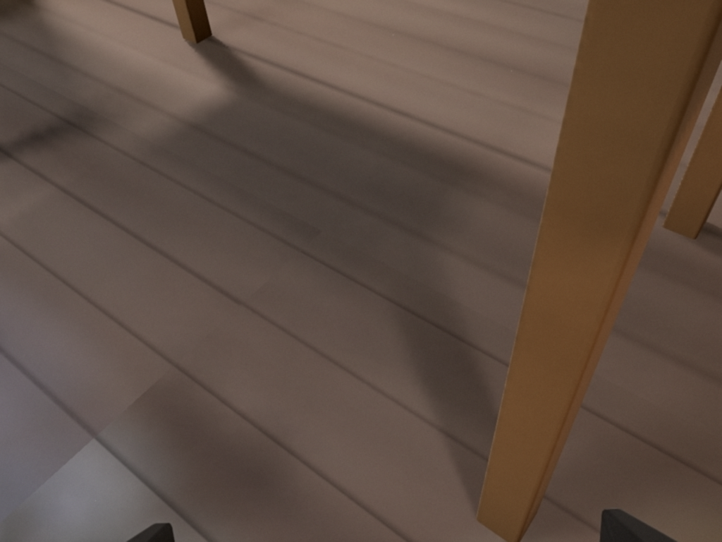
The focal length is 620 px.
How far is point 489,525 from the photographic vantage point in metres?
0.719

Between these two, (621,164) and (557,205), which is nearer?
(621,164)

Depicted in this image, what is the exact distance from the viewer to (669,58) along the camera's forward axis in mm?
266

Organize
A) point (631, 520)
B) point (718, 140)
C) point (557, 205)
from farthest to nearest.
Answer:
point (718, 140) → point (557, 205) → point (631, 520)

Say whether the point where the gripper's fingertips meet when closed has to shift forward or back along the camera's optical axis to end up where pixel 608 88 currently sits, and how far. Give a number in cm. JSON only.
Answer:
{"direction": "forward", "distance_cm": 18.5}

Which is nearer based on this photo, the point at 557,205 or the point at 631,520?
the point at 631,520

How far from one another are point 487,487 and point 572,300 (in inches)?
13.14

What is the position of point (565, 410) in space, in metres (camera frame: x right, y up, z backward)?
(0.158, -0.108, -0.480)

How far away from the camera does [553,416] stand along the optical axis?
0.495m

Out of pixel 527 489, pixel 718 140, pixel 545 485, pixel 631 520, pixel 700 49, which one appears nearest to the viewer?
pixel 631 520

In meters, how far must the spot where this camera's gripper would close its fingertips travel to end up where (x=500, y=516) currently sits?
0.637

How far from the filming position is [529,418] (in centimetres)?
51.9

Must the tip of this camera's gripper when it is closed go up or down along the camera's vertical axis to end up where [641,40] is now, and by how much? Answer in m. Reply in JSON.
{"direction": "up", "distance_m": 0.147}

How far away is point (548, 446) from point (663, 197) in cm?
25.5

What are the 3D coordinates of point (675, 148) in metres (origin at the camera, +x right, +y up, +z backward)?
(0.154, 0.060, -0.305)

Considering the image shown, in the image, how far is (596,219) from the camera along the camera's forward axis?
345mm

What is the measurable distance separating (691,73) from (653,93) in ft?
0.059

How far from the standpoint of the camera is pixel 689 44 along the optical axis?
0.258 metres

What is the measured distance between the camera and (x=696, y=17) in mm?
250

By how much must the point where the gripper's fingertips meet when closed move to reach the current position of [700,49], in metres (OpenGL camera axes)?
(0.136, 0.139, -0.149)

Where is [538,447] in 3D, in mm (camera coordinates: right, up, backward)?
(154, -153, -539)

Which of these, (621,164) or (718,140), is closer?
(621,164)

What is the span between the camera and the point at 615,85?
0.289 m

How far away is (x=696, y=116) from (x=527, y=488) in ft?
1.329

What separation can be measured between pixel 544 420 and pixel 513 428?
0.045m

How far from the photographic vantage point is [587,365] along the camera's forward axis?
43.5 centimetres
